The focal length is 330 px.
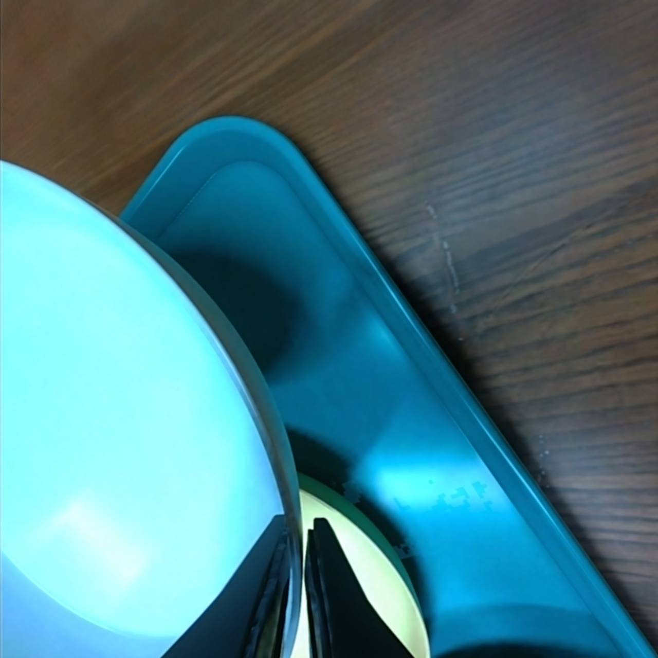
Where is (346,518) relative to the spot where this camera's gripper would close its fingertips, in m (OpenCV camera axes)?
(0.017, 0.039, 0.076)

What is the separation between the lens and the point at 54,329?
10.5 cm

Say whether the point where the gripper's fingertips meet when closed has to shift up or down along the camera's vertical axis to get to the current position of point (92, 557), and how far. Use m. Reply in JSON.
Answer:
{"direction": "down", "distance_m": 0.032}

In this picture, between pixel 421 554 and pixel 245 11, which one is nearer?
pixel 245 11

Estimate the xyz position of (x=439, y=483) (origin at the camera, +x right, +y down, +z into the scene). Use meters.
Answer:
(0.056, 0.079, 0.167)

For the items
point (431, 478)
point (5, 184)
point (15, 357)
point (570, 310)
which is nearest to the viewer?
point (5, 184)

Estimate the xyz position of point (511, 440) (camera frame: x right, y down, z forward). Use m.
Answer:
(0.085, 0.052, 0.154)

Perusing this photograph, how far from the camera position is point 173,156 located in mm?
158

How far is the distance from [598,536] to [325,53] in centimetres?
24.8

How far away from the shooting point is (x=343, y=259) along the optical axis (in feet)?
0.510

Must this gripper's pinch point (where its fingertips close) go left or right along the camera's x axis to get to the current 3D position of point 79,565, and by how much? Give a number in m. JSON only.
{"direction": "left", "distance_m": 0.089}

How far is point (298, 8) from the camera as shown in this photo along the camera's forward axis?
0.467 feet

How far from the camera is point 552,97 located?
0.397 ft

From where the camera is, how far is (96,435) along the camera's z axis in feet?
0.361

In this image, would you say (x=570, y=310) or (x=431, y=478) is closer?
(x=570, y=310)

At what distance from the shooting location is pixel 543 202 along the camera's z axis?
129 millimetres

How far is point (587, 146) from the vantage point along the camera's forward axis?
12.1 cm

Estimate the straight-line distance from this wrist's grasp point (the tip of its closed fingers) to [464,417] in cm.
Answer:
9.0

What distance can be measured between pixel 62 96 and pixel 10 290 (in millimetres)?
162

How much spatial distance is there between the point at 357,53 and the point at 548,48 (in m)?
0.071

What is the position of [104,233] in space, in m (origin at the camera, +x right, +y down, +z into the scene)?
(-0.062, -0.026, 0.091)

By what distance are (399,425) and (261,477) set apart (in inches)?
3.62

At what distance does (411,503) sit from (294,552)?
0.125m

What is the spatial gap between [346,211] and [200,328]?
0.364 ft

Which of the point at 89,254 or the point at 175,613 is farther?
the point at 175,613

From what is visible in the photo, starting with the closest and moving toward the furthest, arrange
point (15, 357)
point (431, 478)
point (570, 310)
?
point (15, 357) < point (570, 310) < point (431, 478)

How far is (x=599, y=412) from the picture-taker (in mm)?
139
